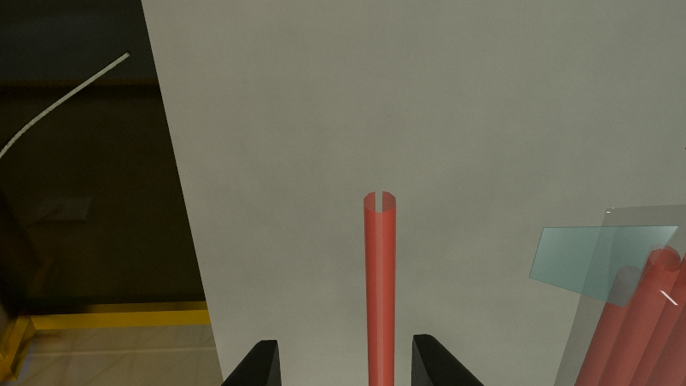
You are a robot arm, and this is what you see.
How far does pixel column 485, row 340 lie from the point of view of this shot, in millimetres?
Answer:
Pixel column 485, row 340 sits about 148 mm away.
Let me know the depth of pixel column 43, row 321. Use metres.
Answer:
Depth: 1.257 m.
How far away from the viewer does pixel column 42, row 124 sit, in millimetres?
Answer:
It's roughly 1017 mm from the lens.
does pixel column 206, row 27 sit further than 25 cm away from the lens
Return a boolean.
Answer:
False
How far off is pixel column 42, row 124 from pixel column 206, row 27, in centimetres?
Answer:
Roughly 100.2 cm in a straight line.
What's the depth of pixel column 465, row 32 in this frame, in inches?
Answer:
It's about 4.0 in away.
